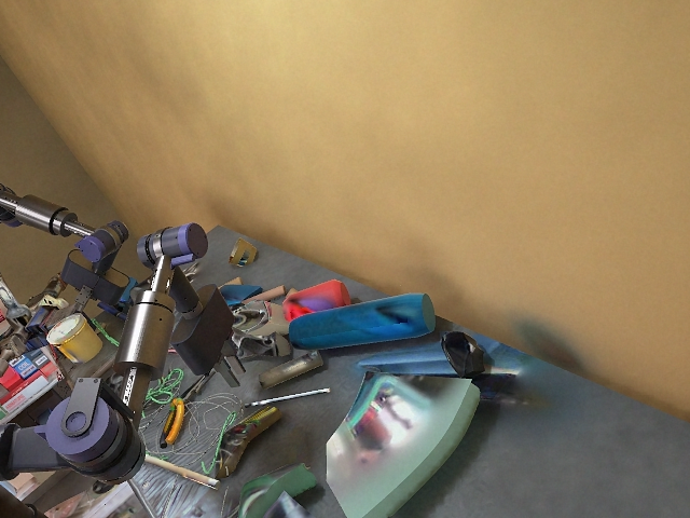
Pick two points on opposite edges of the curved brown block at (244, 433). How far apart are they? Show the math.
Physical size ≈ 15.2 cm
Edge pixels: (215, 468), (269, 405)
Size in pixels = √((269 − 215)² + (468 − 405)²) = 83 px
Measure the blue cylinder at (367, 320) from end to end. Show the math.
Physical size ≈ 31.1 cm
Edge pixels: (289, 331), (434, 312)
Size in pixels = √((434 − 289)² + (331 − 312)²) = 146 px
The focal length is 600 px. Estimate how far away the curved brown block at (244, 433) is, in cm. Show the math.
Distance from the camera = focal length × physical size / size in pixels = 600 × 15.2 / 83 = 109.9 cm
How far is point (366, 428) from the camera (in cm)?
100.7
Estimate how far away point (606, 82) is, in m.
0.65
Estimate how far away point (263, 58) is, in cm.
118.0
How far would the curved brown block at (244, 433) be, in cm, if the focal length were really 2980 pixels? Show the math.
Distance from the camera = focal length × physical size / size in pixels = 2980 × 15.2 / 83 = 545.7 cm
